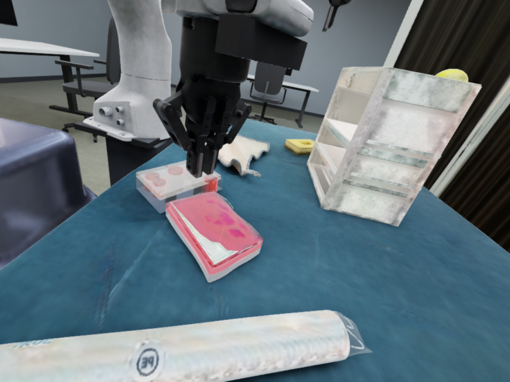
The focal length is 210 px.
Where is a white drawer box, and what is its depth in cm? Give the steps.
Position in the image: (353, 165)
Edges: (359, 217), (414, 71)
Size in pixels = √((414 − 359)² + (217 − 71)²) = 156 px
True size ≈ 24.5 cm
Depth = focal length × true size / size in pixels = 210 × 24.5 / 156 = 33.0 cm
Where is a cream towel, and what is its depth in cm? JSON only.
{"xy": [235, 154], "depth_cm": 50.1}
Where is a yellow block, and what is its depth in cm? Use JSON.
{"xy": [290, 145], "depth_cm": 65.8}
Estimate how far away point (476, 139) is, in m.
0.896
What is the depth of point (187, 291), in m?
0.218
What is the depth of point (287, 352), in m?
0.160
